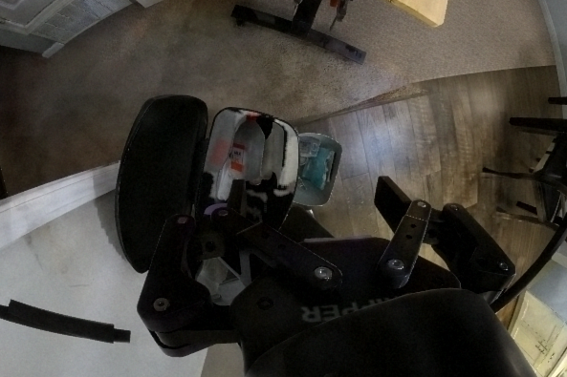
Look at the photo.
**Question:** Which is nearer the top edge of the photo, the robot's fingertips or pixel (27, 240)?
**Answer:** The robot's fingertips are nearer the top of the photo than pixel (27, 240).

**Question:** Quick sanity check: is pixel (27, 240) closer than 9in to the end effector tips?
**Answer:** no

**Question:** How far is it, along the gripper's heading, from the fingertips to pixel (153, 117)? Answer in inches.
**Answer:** That'd be 12.2in.

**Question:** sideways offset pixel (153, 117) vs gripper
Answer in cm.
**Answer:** 25.5cm left, approximately.

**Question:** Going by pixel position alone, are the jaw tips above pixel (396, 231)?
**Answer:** Yes.

